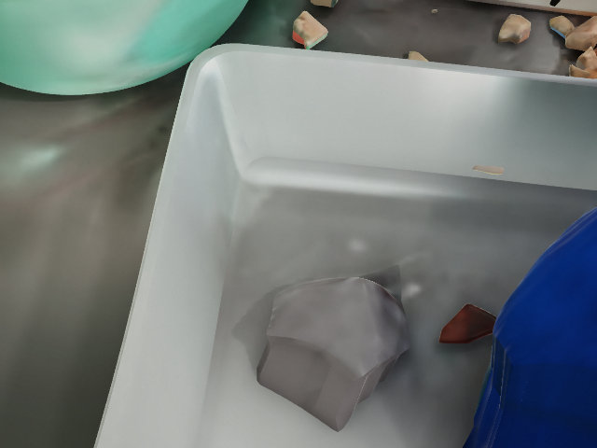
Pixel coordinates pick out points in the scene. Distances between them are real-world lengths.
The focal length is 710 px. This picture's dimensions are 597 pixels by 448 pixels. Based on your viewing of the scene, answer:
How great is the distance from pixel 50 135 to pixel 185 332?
0.196 m

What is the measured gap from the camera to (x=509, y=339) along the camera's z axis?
33.4cm

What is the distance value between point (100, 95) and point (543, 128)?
0.980 ft

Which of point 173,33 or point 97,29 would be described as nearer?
point 97,29

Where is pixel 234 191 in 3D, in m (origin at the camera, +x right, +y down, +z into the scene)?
(-0.040, -0.020, 0.447)

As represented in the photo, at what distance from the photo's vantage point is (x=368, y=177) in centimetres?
45.9

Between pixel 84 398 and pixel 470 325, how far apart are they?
0.722 feet

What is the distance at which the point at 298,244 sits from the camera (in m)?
0.436

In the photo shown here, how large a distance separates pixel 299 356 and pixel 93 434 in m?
0.120

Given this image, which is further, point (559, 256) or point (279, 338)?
point (279, 338)

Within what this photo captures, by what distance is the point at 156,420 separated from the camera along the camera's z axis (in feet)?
1.122

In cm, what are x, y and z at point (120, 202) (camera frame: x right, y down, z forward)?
(-11.5, -1.4, 45.9)

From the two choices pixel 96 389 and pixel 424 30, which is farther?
pixel 424 30

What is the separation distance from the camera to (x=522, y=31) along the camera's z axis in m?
0.512

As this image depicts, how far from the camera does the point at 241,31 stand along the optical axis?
0.530 meters

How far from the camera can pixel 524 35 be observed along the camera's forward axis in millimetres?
513

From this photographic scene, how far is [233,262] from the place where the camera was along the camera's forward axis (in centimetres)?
43.0
